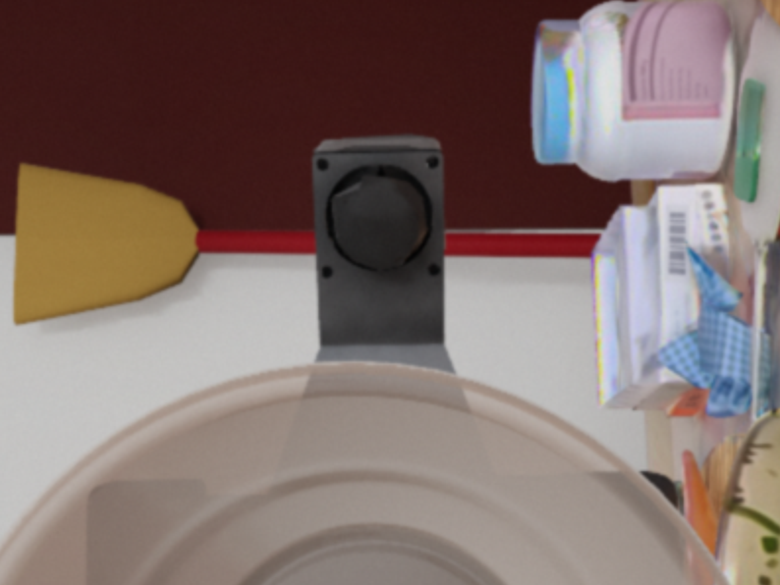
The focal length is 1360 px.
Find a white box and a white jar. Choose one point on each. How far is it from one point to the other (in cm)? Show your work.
White box: at (623, 311), depth ~ 95.4 cm
White jar: at (661, 112), depth ~ 87.0 cm
Difference across the image ~ 12.1 cm
Depth difference = 95.4 - 87.0 = 8.4 cm
Distance = sqrt(difference across the image**2 + depth difference**2) = sqrt(12.1**2 + 8.4**2) = 14.7 cm
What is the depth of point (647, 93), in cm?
86.6
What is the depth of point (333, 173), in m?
0.260
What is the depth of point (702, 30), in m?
0.870
